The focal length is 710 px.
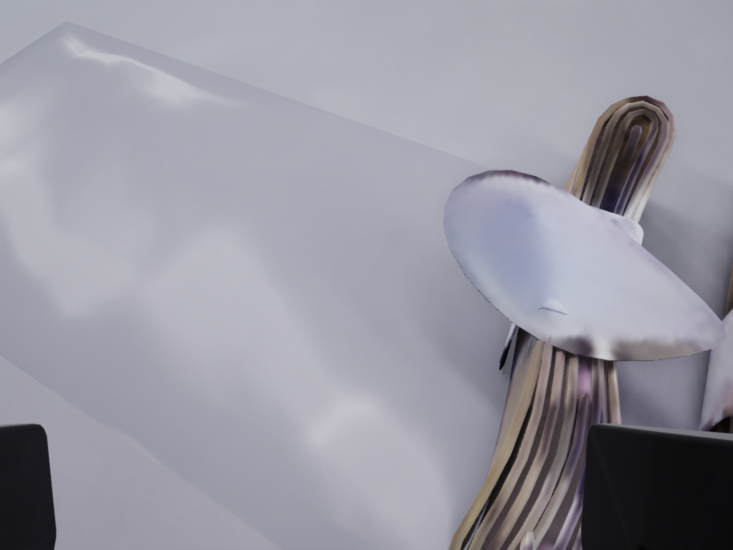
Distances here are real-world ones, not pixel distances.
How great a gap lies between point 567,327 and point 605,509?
5.45 inches

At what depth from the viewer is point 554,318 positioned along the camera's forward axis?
0.671 feet

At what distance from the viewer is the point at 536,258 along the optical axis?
21.3 centimetres

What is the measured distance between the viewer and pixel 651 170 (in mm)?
238

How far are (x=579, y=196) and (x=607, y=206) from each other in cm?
1.1

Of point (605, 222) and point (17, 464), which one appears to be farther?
point (605, 222)

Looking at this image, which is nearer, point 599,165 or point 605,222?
point 605,222

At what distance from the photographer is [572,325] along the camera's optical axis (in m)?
0.20

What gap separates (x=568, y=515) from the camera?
17.8cm

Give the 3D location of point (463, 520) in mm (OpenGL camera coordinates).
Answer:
(24, -61, -177)

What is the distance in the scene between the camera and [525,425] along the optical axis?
19.4 cm

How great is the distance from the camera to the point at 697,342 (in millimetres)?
198

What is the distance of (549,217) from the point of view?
0.22 meters

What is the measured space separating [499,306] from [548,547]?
0.221 ft

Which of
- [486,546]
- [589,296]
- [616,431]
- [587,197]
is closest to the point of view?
[616,431]

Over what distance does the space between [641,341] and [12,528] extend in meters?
0.17

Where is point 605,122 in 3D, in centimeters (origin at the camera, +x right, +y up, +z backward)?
(8.5, 5.4, -25.1)
